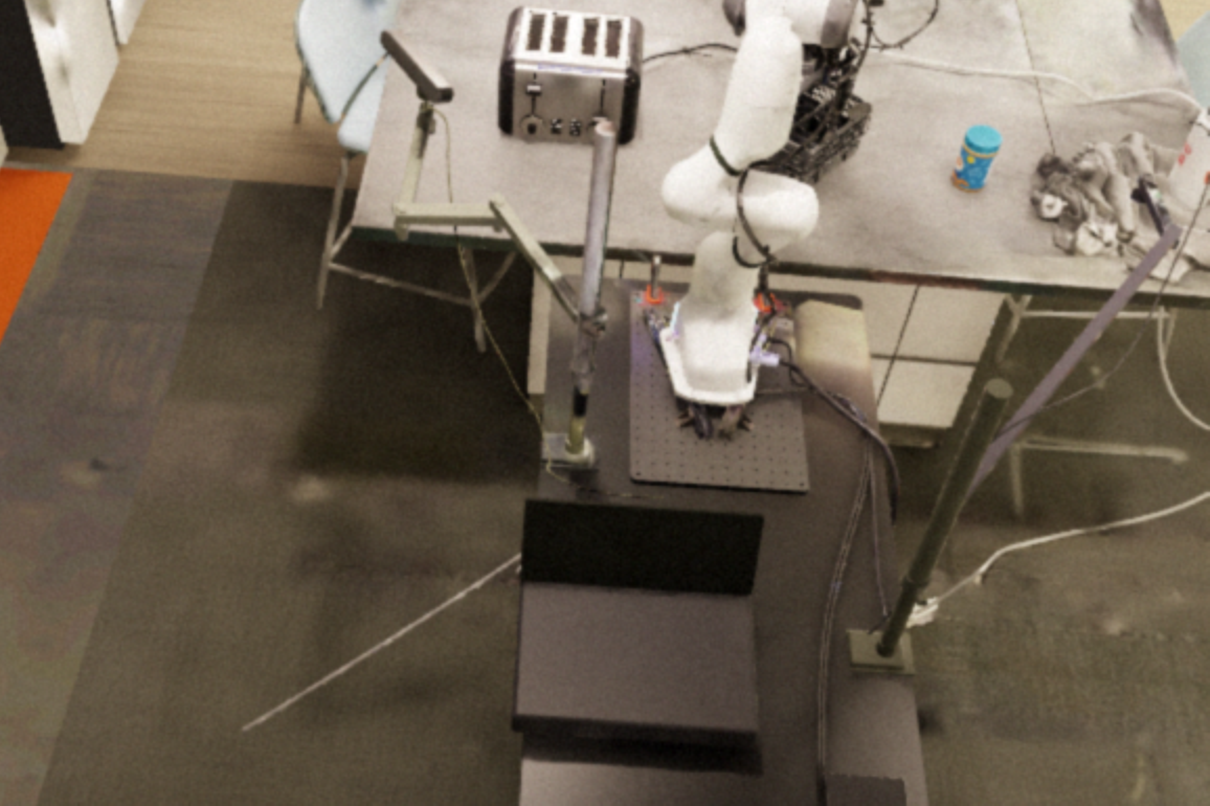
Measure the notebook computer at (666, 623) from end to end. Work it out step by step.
Real span ≈ 36.0 cm
Opposite edges: (517, 614), (753, 629)
Span in the image = √((753 − 517)² + (629 − 614)²) = 236 px
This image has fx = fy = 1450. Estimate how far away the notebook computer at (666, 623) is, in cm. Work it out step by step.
Distance from the camera = focal length × real span ÷ span in the image = 1450 × 36.0 ÷ 236 = 221.2 cm
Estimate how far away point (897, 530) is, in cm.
363.0
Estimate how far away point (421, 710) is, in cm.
324.3
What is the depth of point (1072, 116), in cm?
321.2
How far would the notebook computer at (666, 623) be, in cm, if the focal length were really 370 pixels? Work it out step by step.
Distance from the camera = focal length × real span ÷ span in the image = 370 × 36.0 ÷ 236 = 56.4 cm
